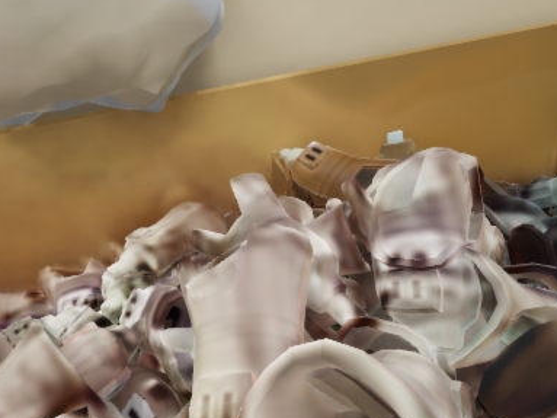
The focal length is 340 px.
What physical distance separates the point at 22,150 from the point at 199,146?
0.072 m

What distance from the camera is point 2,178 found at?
118mm

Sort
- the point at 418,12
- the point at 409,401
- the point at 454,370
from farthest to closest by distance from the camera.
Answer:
the point at 418,12
the point at 454,370
the point at 409,401

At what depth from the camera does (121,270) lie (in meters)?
0.109

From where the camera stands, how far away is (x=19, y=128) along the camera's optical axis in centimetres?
11.6

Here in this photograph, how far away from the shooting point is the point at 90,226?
13.5 centimetres

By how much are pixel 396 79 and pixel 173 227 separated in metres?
0.114

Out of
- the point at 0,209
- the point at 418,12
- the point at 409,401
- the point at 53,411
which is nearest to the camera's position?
the point at 409,401

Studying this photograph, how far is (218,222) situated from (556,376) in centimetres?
10.8

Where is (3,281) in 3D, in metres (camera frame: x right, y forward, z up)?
(-0.124, 0.129, -0.033)

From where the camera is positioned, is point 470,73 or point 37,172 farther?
point 470,73

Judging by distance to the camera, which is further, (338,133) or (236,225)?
(338,133)

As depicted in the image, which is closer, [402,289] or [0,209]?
[402,289]

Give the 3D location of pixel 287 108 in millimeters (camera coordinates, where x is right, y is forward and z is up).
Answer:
(2, 149, 42)

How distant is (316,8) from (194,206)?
0.311 feet

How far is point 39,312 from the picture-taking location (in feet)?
0.412

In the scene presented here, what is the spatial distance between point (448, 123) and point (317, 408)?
6.37 inches

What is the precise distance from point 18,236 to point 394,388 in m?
0.155

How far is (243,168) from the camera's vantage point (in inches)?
5.93

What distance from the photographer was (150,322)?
8.4 cm

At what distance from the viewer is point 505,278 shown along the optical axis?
0.234ft

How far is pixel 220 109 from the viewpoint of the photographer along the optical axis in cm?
14.0

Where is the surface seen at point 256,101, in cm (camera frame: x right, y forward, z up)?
(-1.1, 14.4, 4.5)
